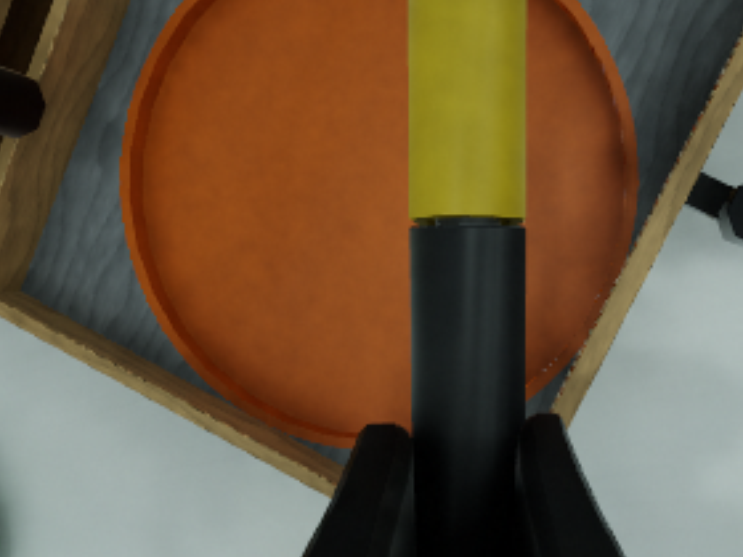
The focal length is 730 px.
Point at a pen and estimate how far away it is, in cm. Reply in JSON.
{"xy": [476, 383], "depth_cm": 8.6}
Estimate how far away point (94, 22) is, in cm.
18.4
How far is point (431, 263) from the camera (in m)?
0.09
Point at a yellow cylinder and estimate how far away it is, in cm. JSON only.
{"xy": [460, 123], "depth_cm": 8.3}
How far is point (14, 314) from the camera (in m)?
0.19
